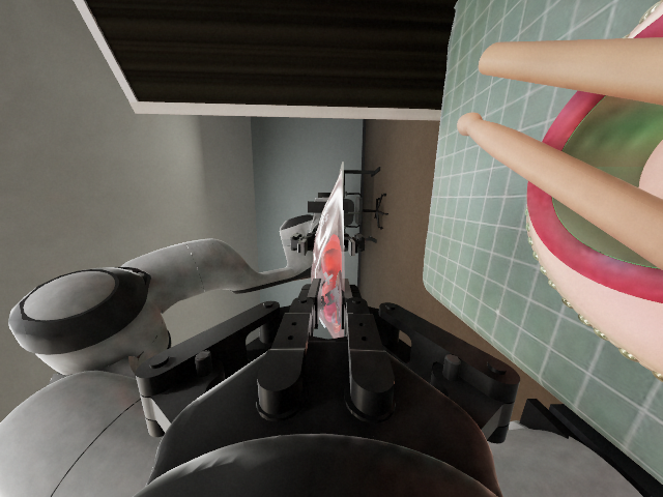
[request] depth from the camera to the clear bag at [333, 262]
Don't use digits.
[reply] One hundred forty-two millimetres.
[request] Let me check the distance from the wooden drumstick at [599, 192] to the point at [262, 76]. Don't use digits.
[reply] Eight hundred ninety-nine millimetres.
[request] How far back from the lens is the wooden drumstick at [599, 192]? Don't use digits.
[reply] Seventy-four millimetres.
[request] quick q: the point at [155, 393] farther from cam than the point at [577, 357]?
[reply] No.
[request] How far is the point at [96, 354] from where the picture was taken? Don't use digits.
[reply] Two hundred thirty millimetres.
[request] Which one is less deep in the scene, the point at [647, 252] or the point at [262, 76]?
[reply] The point at [647, 252].
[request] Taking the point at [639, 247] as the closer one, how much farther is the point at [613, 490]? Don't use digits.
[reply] One hundred eighteen millimetres.
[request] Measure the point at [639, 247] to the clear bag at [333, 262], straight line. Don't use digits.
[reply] One hundred twenty-eight millimetres.
